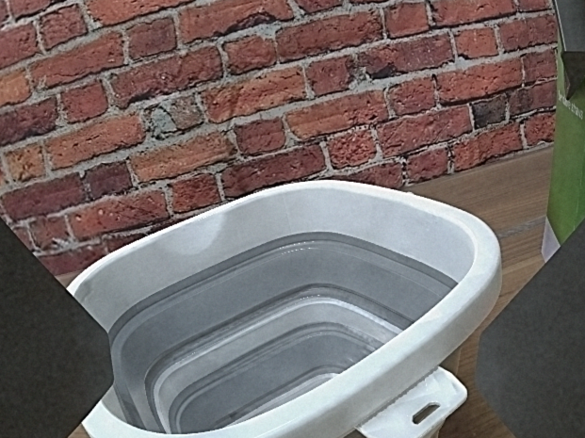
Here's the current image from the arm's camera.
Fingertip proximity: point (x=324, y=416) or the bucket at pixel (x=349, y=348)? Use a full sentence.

For point (x=324, y=416) versus the bucket, the item nearer the tool tip is point (x=324, y=416).

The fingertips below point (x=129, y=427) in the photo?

No.

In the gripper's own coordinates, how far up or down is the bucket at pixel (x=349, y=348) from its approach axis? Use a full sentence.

In the gripper's own frame, the vertical correction needed to align with the bucket at pixel (x=349, y=348) is 12.4 cm down.

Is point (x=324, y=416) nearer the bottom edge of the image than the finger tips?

Yes.

